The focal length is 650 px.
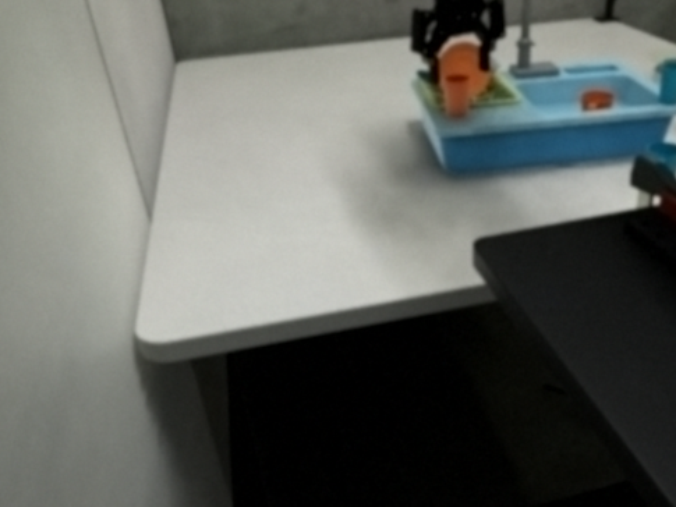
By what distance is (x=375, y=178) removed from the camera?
1033 mm

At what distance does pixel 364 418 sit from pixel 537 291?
0.990 metres

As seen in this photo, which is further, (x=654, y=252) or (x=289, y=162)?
(x=289, y=162)

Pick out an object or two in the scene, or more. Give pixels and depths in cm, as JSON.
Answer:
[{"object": "orange cup", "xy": [459, 98], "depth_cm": 97.1}, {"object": "light blue toy sink", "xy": [595, 133], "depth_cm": 97.7}, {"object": "yellow dish rack", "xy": [496, 78], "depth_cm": 113.4}]

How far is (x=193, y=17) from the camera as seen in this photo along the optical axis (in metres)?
1.742

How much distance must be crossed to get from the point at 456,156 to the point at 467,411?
2.282 ft

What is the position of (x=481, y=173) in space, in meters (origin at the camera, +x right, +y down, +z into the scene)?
(0.227, -0.126, 1.016)

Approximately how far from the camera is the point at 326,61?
1663mm

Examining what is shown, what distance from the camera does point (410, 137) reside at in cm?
117.5

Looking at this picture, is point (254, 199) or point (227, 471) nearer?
point (254, 199)

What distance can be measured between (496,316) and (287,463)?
94.8 centimetres

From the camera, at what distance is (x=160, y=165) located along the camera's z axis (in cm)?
115.9

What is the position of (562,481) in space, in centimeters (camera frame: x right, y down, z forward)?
(45.0, 45.8, 125.7)

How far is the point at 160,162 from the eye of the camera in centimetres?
117.2

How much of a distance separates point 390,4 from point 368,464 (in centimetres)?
120.5

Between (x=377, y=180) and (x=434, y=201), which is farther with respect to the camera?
(x=377, y=180)

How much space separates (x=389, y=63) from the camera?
161.0 cm

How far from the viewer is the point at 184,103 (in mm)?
1451
